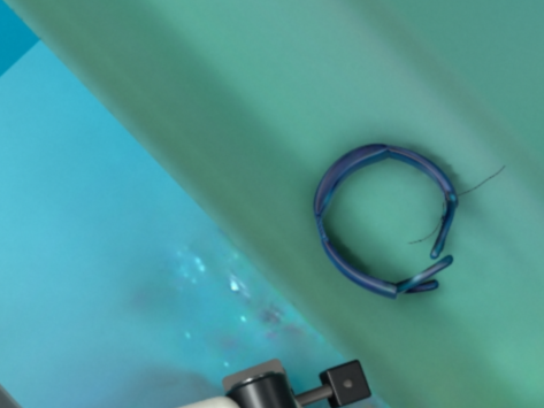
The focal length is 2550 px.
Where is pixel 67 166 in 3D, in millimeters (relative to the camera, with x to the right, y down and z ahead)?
(-227, -42, 2825)

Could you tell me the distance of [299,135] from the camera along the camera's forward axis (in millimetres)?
2826

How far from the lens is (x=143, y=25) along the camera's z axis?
2.85 meters

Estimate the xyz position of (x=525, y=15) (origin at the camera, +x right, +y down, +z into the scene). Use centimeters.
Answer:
(28.1, -21.0, 283.7)

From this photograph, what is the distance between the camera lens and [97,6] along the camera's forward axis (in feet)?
9.35

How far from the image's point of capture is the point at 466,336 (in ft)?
9.16

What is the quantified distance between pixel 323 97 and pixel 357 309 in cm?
24.0

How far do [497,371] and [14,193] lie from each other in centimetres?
56.7

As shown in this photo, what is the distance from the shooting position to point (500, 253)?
2.80 m

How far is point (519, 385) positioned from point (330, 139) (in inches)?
13.41

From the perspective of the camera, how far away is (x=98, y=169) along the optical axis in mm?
2823

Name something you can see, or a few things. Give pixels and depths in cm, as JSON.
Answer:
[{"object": "dark blue open ring", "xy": [383, 287], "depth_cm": 274.6}]

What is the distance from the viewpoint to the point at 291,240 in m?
2.81

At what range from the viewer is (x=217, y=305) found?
2.80m

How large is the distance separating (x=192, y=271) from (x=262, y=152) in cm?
15.4
